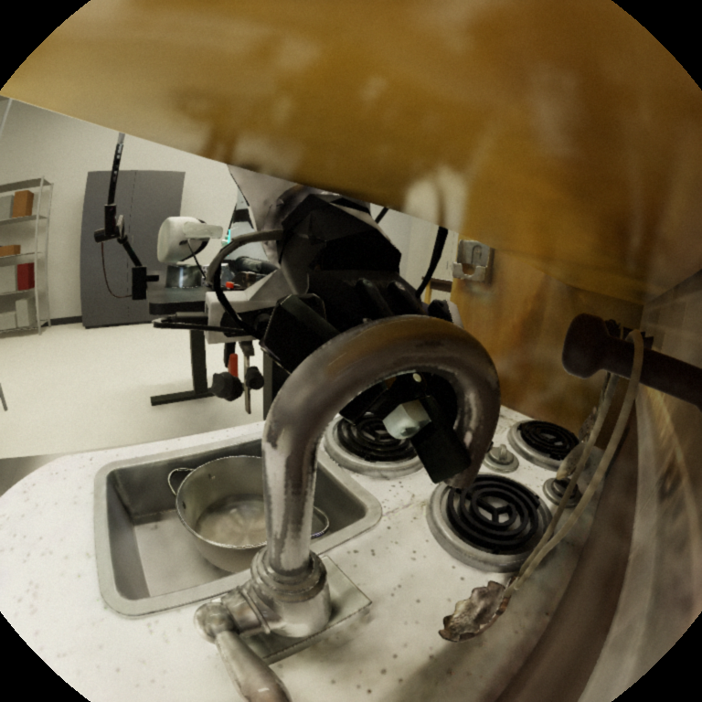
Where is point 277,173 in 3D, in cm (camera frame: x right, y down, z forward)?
(-2.3, -5.6, 8.1)

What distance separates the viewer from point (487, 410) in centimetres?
11.0

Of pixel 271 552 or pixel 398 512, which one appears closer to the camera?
pixel 271 552

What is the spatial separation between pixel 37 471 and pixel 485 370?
1.347ft

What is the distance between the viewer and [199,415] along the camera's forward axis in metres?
1.37

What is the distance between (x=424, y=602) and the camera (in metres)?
0.16

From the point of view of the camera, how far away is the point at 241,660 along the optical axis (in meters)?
0.07

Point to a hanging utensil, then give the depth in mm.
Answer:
[494,595], 97 mm

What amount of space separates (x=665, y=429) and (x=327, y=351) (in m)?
0.13

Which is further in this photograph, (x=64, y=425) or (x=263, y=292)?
(x=64, y=425)

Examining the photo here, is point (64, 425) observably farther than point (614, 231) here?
Yes

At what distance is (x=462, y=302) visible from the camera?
552 mm

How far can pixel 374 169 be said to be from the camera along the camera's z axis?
0.236 feet

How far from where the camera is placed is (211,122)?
4.3 centimetres

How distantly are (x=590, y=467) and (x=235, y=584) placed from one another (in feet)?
1.46

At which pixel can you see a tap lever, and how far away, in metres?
[248,675], 0.065 metres

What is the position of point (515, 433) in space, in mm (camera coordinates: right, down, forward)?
(239, 120, 380)

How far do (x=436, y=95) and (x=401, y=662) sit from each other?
240mm

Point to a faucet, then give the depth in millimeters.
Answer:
(431, 345), 90 millimeters

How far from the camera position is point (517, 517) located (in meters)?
0.23
